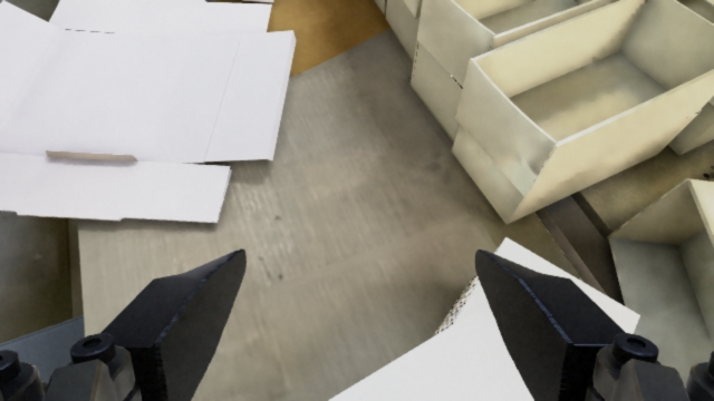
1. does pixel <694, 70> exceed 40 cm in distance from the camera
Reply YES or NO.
NO
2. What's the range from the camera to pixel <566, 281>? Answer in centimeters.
10.0 cm
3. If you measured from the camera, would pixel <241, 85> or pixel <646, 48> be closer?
pixel <646, 48>
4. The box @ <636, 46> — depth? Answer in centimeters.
32.0 cm
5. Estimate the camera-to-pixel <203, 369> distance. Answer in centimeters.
9.8 cm
